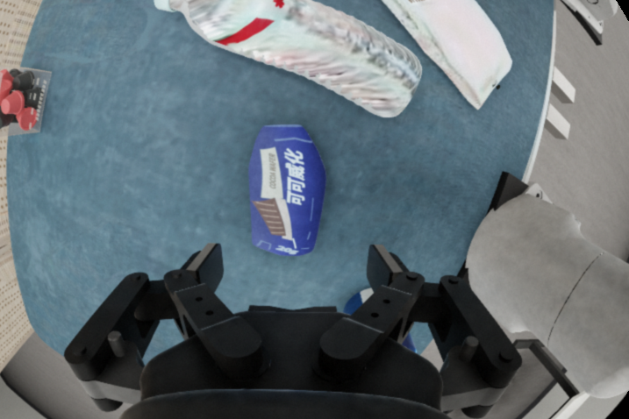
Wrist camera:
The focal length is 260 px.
Q: is the gripper right of the clear plastic box at (22,107)
Return JSON.
A: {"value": true}
Q: Need to align with the blue snack package at (272,187): what's my horizontal and vertical correction, in m? A rough figure will do. Return JSON. Positive means left and up.
A: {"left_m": 0.02, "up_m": 0.03}
Q: How far in front of the end effector tip, along its axis, is the plastic water bottle at (334,54), in m? A rough figure will do. Return JSON.
A: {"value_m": 0.04}
Q: Q: in the gripper frame, how should the end effector translate to align with the plastic water bottle at (334,54), in m? A rough figure will do. Return JSON. Use signs: + is left and up.
A: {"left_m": -0.03, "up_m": 0.13}
Q: Is the gripper currently to the right of the surface at (370,65), so that it must move left? Return JSON.
A: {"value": false}
Q: how far ahead of the gripper tips is the clear plastic box at (22,107) along its axis
(in m) A rough figure will do. Return JSON.
A: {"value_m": 0.06}
